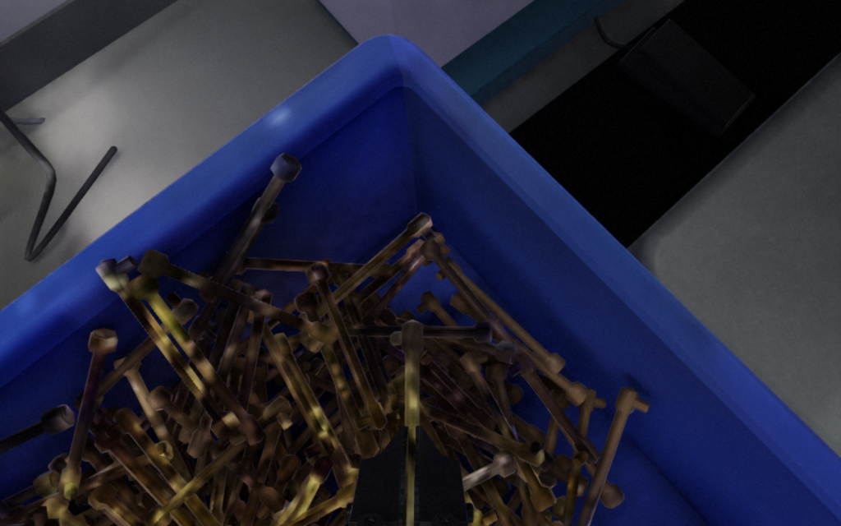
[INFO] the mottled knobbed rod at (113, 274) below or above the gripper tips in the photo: above
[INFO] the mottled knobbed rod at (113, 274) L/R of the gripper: left
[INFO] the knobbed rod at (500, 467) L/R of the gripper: right
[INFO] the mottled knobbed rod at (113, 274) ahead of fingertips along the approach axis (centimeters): 1.7
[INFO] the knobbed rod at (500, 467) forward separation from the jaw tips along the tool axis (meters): 0.042
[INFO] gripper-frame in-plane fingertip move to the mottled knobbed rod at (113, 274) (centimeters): left by 11.3 and up by 5.3
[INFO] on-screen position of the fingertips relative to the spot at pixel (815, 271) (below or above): below
